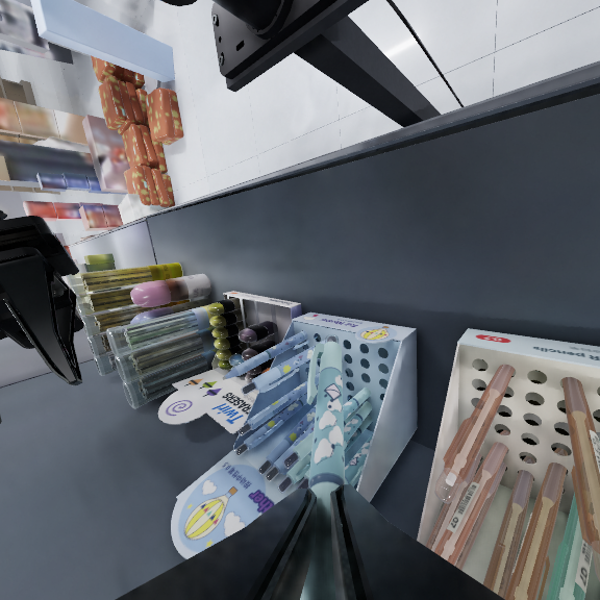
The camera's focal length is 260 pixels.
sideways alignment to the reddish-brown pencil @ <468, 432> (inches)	3.1 right
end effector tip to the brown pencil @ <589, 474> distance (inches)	5.0
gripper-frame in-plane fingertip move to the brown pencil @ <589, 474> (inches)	4.6 right / 0.5 down
